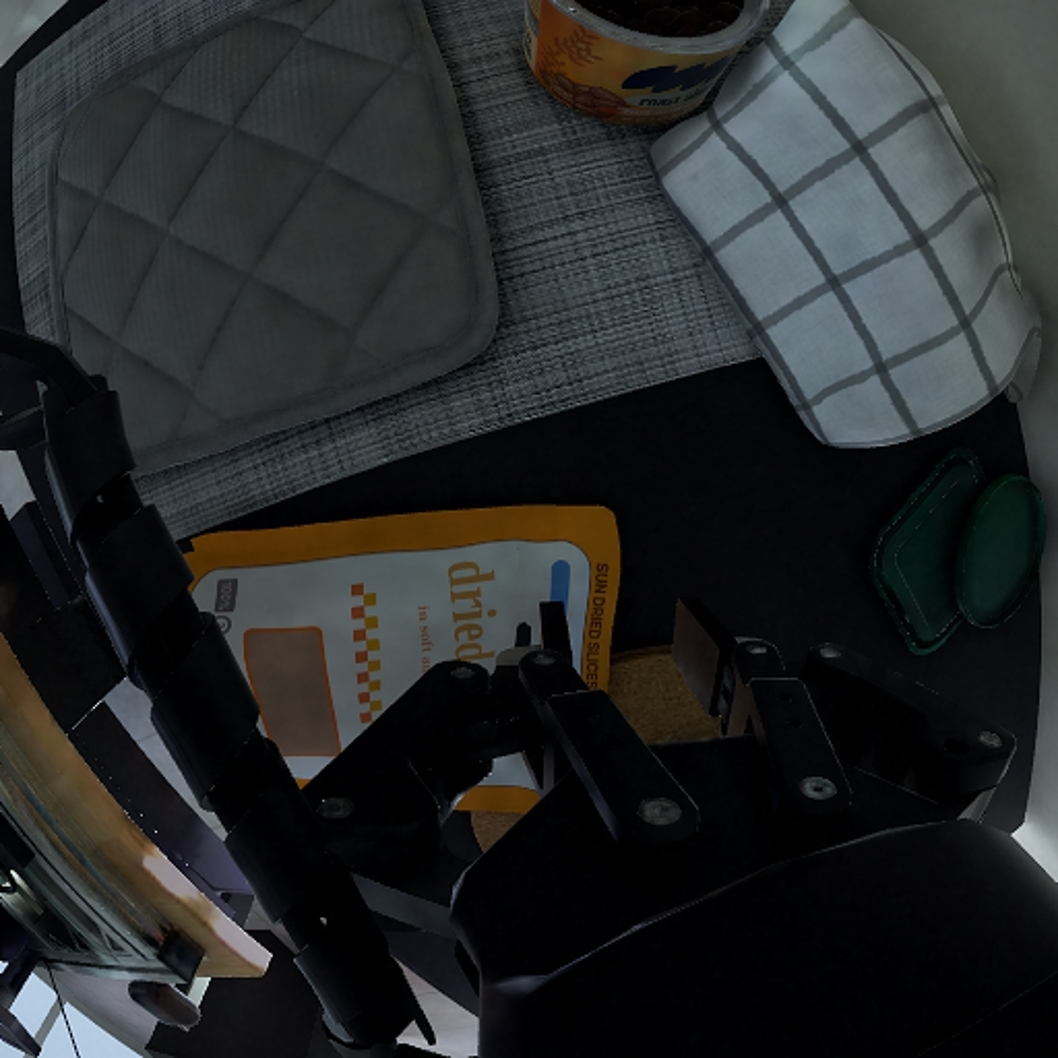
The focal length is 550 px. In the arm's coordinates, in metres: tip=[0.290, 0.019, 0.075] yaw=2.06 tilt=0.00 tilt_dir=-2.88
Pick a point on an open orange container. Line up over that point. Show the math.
Open orange container: at (620, 71)
Spot straight below the gripper: (595, 577)
Offset right in the image ~ 0.004 m
Offset up in the image ~ 0.190 m
Image right, in the arm's axes = (cos(yaw), sin(yaw)) = (cos(2.06), sin(2.06)) = (-0.470, 0.883)
Image up, in the arm's axes = (-sin(yaw), cos(yaw)) = (-0.883, -0.470)
Move = offset right * image right + offset up * image up = 0.004 * (-0.470, 0.883) + 0.190 * (-0.883, -0.470) = (-0.170, -0.086) m
Target = tip + move = (0.290, 0.019) + (-0.170, -0.086) = (0.120, -0.067) m
Length of the move = sqrt((-0.170)**2 + (-0.086)**2) = 0.191 m
Lined up already (within 0.02 m)? 0.191 >= 0.02, so no
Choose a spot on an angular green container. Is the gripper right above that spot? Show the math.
Angular green container: at (908, 573)
Spot straight below the gripper: (595, 577)
Offset right in the image ~ 0.162 m
Offset up in the image ~ -0.006 m
Image right, in the arm's axes = (cos(yaw), sin(yaw)) = (cos(2.06), sin(2.06)) = (-0.470, 0.883)
Image up, in the arm's axes = (-sin(yaw), cos(yaw)) = (-0.883, -0.470)
Move = offset right * image right + offset up * image up = 0.162 * (-0.470, 0.883) + (-0.006) * (-0.883, -0.470) = (-0.071, 0.146) m
Target = tip + move = (0.290, 0.019) + (-0.071, 0.146) = (0.219, 0.165) m
Length of the move = sqrt((-0.071)**2 + 0.146**2) = 0.162 m
Lined up (within 0.02 m)? 0.162 >= 0.02, so no
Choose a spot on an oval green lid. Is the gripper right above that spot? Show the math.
Oval green lid: at (1001, 589)
Spot straight below the gripper: (595, 577)
Offset right in the image ~ 0.243 m
Offset up in the image ~ -0.018 m
Image right, in the arm's axes = (cos(yaw), sin(yaw)) = (cos(2.06), sin(2.06)) = (-0.470, 0.883)
Image up, in the arm's axes = (-sin(yaw), cos(yaw)) = (-0.883, -0.470)
Move = offset right * image right + offset up * image up = 0.243 * (-0.470, 0.883) + (-0.018) * (-0.883, -0.470) = (-0.098, 0.223) m
Target = tip + move = (0.290, 0.019) + (-0.098, 0.223) = (0.192, 0.242) m
Length of the move = sqrt((-0.098)**2 + 0.223**2) = 0.244 m
Lined up (within 0.02 m)? 0.244 >= 0.02, so no
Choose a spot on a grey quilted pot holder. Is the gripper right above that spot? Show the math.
Grey quilted pot holder: at (189, 189)
Spot straight below the gripper: (595, 577)
Offset right in the image ~ -0.171 m
Offset up in the image ~ 0.172 m
Image right, in the arm's axes = (cos(yaw), sin(yaw)) = (cos(2.06), sin(2.06)) = (-0.470, 0.883)
Image up, in the arm's axes = (-sin(yaw), cos(yaw)) = (-0.883, -0.470)
Move = offset right * image right + offset up * image up = -0.171 * (-0.470, 0.883) + 0.172 * (-0.883, -0.470) = (-0.072, -0.232) m
Target = tip + move = (0.290, 0.019) + (-0.072, -0.232) = (0.218, -0.213) m
Length of the move = sqrt((-0.072)**2 + (-0.232)**2) = 0.243 m
Lined up (within 0.02 m)? 0.243 >= 0.02, so no
